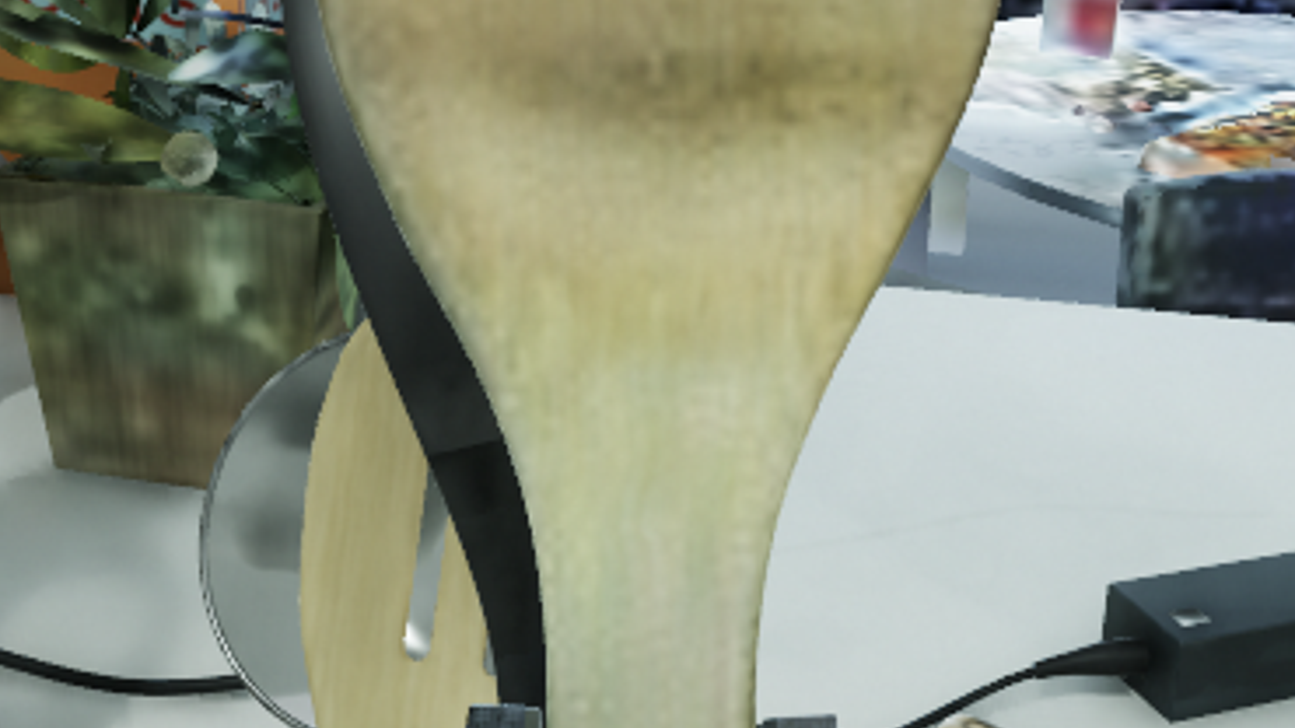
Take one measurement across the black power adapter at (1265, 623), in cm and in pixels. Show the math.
Actual size ≈ 5.5 cm
Edges: (1254, 556), (1279, 699)
Size in pixels = √((1279 − 1254)² + (699 − 556)²) = 145 px
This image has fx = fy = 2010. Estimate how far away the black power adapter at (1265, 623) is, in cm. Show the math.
Depth = focal length × actual size / size in pixels = 2010 × 5.5 / 145 = 76.2 cm
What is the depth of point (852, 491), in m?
0.865
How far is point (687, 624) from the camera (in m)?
0.185
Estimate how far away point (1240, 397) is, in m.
0.991
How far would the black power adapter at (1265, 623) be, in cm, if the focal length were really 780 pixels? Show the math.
Depth = focal length × actual size / size in pixels = 780 × 5.5 / 145 = 29.6 cm
